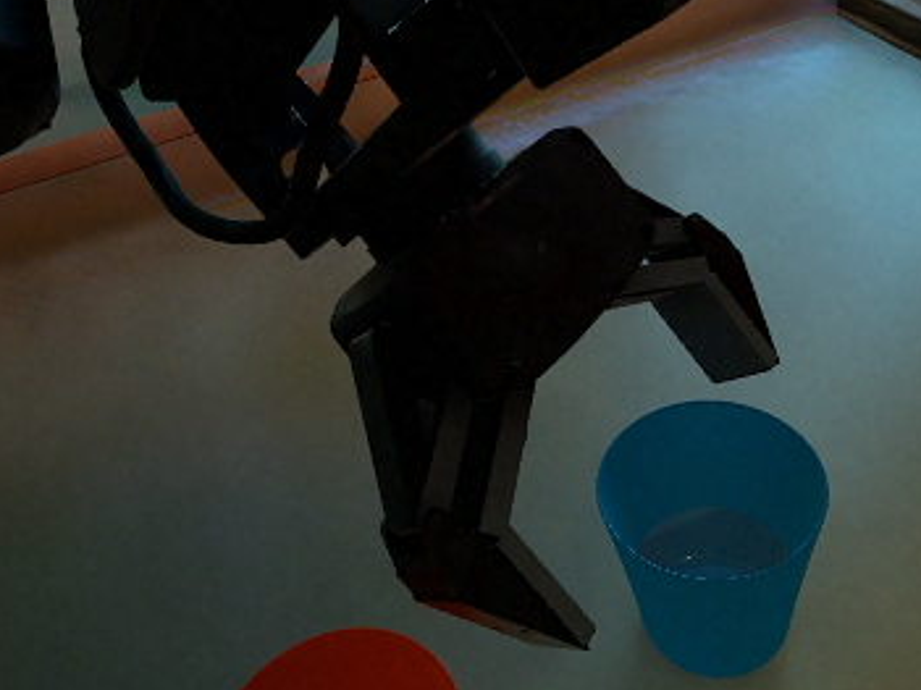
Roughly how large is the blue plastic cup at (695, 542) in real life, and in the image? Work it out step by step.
True size ≈ 9.8 cm
Edges: (660, 650), (741, 404)
Apparent size = √((741 - 660)² + (650 - 404)²) = 259 px
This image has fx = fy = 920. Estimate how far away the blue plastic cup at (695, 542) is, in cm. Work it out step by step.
Distance from the camera = focal length · true size / apparent size = 920 · 9.8 / 259 = 34.8 cm
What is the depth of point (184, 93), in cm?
27.3
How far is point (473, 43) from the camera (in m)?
0.188
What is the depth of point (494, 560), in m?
0.228
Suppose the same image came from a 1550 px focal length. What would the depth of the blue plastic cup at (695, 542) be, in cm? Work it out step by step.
Distance from the camera = focal length · true size / apparent size = 1550 · 9.8 / 259 = 58.6 cm
